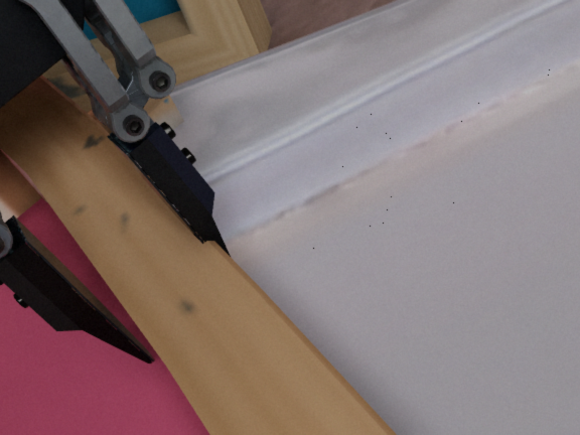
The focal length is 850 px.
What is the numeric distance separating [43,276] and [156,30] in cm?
31.8

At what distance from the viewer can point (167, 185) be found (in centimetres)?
23.5

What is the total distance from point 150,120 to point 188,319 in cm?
5.5

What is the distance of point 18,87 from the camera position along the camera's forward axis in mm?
207

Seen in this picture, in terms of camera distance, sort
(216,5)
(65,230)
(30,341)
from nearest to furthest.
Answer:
(30,341) → (65,230) → (216,5)

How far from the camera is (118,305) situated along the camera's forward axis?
29.5cm

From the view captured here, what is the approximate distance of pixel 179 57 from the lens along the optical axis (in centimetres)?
50.6

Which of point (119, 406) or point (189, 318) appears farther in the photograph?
point (119, 406)

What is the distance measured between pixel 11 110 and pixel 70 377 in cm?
12.2

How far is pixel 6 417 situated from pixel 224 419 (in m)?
0.113

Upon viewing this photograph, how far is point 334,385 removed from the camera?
0.646 feet

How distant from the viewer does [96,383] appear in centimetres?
27.6

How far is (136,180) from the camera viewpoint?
0.929ft

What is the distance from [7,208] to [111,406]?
0.123 meters

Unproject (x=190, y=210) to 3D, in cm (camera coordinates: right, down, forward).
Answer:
(-2.8, -0.2, 24.0)

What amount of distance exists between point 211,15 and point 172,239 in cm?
26.3

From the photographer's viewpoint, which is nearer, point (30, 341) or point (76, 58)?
point (76, 58)

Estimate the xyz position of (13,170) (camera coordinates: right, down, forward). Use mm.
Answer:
(-112, -19, 348)

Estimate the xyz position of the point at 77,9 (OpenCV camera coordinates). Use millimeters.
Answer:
(-51, -50, 206)

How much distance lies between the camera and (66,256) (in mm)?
326

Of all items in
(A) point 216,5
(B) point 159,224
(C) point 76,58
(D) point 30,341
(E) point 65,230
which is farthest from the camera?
(A) point 216,5

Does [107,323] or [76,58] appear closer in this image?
[76,58]

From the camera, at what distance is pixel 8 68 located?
20.4cm
